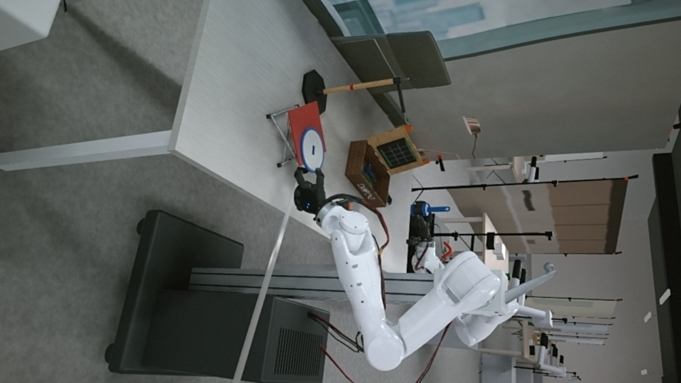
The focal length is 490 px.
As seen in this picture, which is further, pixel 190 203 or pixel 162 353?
pixel 190 203

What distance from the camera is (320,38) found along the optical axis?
1.71 meters

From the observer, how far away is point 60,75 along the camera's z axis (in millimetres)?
1626

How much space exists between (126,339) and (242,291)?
41.2 centimetres

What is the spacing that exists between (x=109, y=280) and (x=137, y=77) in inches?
30.65

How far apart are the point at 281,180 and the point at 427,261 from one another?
808 millimetres

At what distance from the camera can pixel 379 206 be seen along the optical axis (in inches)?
80.02

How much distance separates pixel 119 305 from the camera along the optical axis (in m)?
1.79

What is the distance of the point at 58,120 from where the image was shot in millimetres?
1614

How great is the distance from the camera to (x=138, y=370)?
1686 millimetres

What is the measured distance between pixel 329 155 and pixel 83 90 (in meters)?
0.88

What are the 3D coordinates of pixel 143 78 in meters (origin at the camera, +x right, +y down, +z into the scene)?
(-0.778, -0.448, 1.942)

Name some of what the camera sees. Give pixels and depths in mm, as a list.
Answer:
- solar panel (401, 154): 1964 mm
- crate (359, 149): 1865 mm
- pole (318, 87): 1650 mm
- stool (298, 124): 1397 mm
- round disc (314, 141): 1468 mm

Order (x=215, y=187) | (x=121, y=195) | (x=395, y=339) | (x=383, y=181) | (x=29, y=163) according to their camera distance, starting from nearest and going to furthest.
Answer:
(x=395, y=339) < (x=29, y=163) < (x=121, y=195) < (x=383, y=181) < (x=215, y=187)

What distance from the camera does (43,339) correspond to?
1534 millimetres

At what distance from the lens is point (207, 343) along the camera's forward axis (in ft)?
5.25

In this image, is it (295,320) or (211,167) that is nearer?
(211,167)

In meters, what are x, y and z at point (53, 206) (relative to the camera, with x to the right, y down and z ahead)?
(-0.926, 0.049, 1.584)
